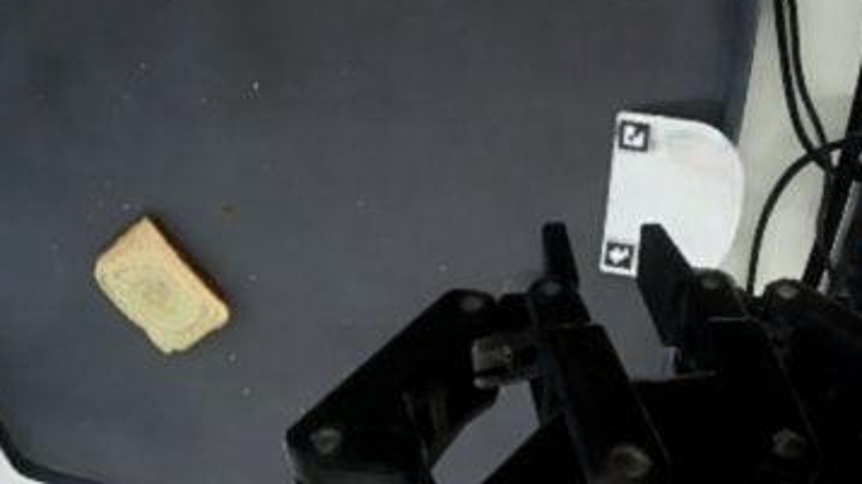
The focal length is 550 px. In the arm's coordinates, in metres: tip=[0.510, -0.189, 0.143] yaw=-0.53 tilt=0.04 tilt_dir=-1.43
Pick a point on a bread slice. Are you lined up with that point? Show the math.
Bread slice: at (162, 307)
Spot straight below the gripper: (541, 106)
Offset right in the picture ≈ -0.309 m
Offset up in the picture ≈ -0.144 m
Picture right, in the arm's axes = (cos(yaw), sin(yaw)) = (cos(-0.53), sin(-0.53)) = (0.863, -0.506)
Picture up, in the arm's axes = (-sin(yaw), cos(yaw)) = (0.506, 0.863)
Move = offset right × picture right + offset up × picture up = -0.309 × (0.863, -0.506) + (-0.144) × (0.506, 0.863) = (-0.340, 0.032) m
New position = tip + move = (0.510, -0.189) + (-0.340, 0.032) = (0.170, -0.157) m
Length of the move = √((-0.340)² + 0.032²) = 0.342 m
Lined up (within 0.02 m)? 0.342 ≥ 0.02, so no
